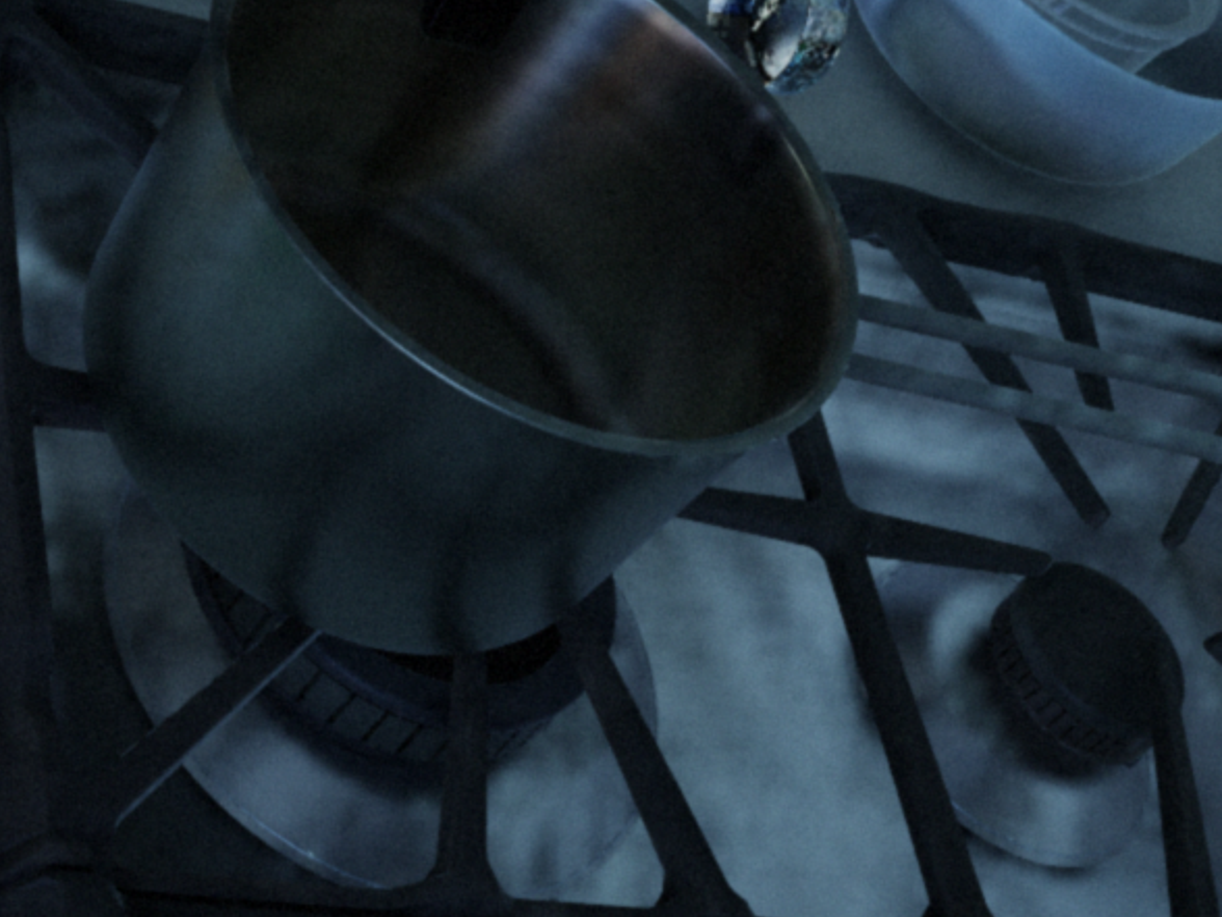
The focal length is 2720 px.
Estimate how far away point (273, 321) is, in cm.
59.2
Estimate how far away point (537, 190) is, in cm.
73.1
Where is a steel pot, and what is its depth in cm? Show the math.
Pixel: (520, 298)
Endpoints: (494, 648), (812, 154)
Apparent size = √((812 - 494)² + (648 - 154)²) = 588 px
True size ≈ 14.6 cm
Depth = focal length × true size / apparent size = 2720 × 14.6 / 588 = 67.5 cm
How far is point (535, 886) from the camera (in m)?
0.725
